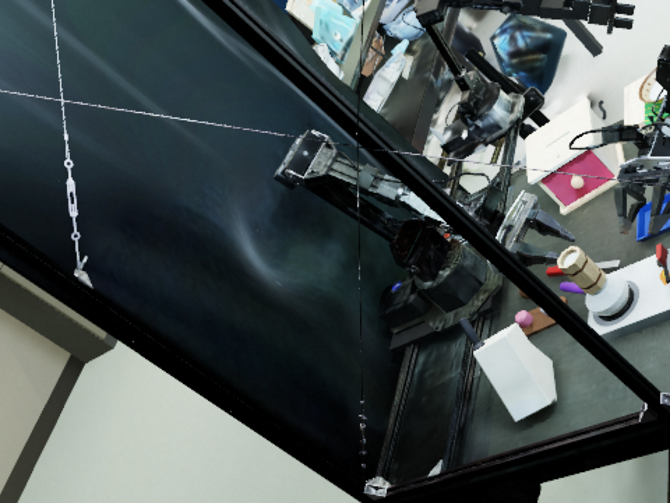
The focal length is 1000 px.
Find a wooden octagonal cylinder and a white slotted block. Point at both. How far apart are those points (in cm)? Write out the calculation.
Wooden octagonal cylinder: at (593, 280), depth ≈ 160.5 cm
White slotted block: at (531, 390), depth ≈ 163.4 cm
Gap across the image ≈ 20.5 cm
Depth gap = 163.4 - 160.5 = 2.9 cm
Straight-line distance = sqrt(gap across the image^2 + depth gap^2) = sqrt(20.5^2 + 2.9^2) = 20.7 cm
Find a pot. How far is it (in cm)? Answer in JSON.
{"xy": [599, 303], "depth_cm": 162.5}
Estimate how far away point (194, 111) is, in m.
1.856
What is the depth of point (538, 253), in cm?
167.6
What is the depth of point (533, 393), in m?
1.633
